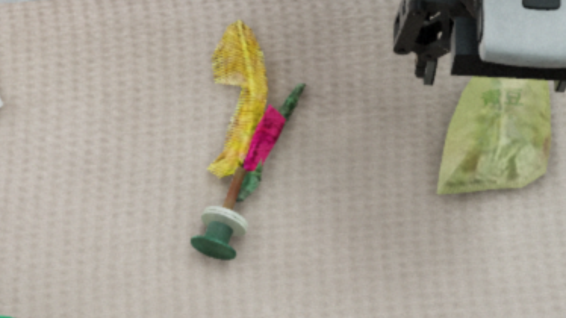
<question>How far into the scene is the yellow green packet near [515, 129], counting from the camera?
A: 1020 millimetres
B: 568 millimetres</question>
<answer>A</answer>
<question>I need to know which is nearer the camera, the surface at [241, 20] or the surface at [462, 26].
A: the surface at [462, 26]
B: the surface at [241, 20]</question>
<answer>A</answer>
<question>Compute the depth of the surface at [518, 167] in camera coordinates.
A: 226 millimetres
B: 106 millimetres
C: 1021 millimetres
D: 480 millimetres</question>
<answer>C</answer>
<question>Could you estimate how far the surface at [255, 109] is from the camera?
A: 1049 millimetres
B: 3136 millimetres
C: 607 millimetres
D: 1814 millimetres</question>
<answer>A</answer>
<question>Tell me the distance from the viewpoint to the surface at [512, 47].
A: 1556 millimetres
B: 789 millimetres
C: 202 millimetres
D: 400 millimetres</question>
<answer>B</answer>
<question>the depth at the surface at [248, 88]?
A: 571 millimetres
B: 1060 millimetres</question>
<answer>B</answer>
